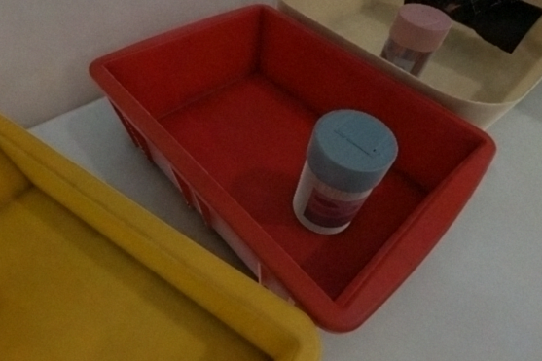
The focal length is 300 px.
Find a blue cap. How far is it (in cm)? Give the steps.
Pixel: (333, 158)
Edge pixels: (311, 138), (391, 164)
Apparent size = √((391 - 311)² + (164 - 138)²) = 84 px
Real size ≈ 4.6 cm
Distance from the camera = focal length × real size / apparent size = 300 × 4.6 / 84 = 16.4 cm
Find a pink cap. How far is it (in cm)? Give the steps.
Pixel: (405, 28)
Edge pixels: (396, 15), (443, 39)
Apparent size = √((443 - 396)² + (39 - 15)²) = 53 px
Real size ≈ 4.9 cm
Distance from the camera = focal length × real size / apparent size = 300 × 4.9 / 53 = 27.7 cm
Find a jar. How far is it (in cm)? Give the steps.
Pixel: (327, 216)
Edge pixels: (296, 190), (355, 215)
Apparent size = √((355 - 296)² + (215 - 190)²) = 64 px
Real size ≈ 4.5 cm
Distance from the camera = focal length × real size / apparent size = 300 × 4.5 / 64 = 21.1 cm
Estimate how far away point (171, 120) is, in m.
0.285
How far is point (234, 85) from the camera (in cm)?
32.4
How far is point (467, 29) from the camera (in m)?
0.446
